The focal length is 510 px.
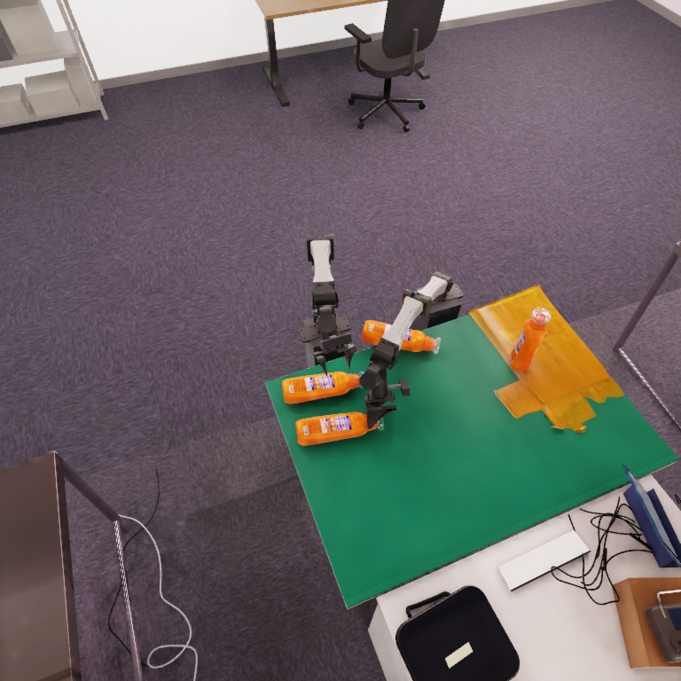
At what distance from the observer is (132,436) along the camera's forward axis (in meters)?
2.553

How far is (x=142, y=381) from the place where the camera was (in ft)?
8.986

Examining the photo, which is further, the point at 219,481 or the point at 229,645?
the point at 219,481

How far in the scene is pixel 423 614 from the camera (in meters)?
1.371

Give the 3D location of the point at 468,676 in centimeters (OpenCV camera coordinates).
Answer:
(32.4, 84.8, 128.5)

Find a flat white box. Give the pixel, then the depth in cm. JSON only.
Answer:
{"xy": [556, 550], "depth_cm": 153.6}

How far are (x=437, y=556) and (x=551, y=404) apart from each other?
2.261 ft

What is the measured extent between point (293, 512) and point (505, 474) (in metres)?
1.067

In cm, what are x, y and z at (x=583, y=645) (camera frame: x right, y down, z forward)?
(67.2, 84.1, 140.4)

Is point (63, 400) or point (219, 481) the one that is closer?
point (219, 481)

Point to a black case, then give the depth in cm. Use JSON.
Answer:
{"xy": [426, 640], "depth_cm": 133.0}

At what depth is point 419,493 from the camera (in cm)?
163.6

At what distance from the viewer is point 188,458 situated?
2.484 metres

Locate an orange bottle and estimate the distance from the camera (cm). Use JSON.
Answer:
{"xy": [303, 387], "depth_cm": 178.5}

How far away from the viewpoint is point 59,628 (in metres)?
1.392

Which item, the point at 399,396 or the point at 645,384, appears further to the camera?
the point at 645,384

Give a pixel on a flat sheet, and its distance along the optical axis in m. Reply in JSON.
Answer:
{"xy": [561, 379], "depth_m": 1.876}

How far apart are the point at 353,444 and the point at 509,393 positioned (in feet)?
1.980

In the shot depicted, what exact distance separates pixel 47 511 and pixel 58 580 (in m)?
0.219

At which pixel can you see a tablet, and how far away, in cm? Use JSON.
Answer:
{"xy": [653, 514], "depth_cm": 151.5}

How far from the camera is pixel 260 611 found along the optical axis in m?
2.100

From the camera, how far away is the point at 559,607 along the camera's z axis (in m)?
1.457

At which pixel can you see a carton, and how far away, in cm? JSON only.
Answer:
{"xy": [641, 645], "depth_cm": 132.4}
